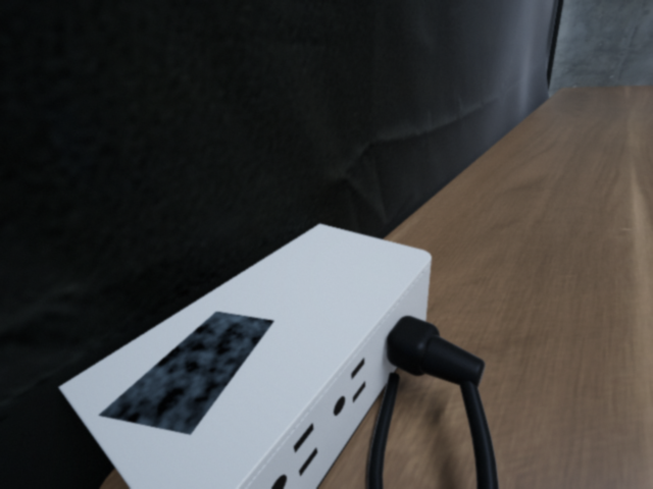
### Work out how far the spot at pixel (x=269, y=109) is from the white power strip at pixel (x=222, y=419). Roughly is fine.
~12cm

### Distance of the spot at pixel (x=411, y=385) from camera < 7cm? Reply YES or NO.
NO

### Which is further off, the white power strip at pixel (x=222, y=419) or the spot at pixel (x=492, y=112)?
The spot at pixel (x=492, y=112)

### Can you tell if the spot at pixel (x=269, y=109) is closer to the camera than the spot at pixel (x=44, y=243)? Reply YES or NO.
NO

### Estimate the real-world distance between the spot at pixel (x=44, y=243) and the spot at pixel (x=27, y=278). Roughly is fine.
~1cm

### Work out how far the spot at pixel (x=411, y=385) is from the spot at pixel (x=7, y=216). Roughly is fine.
~16cm

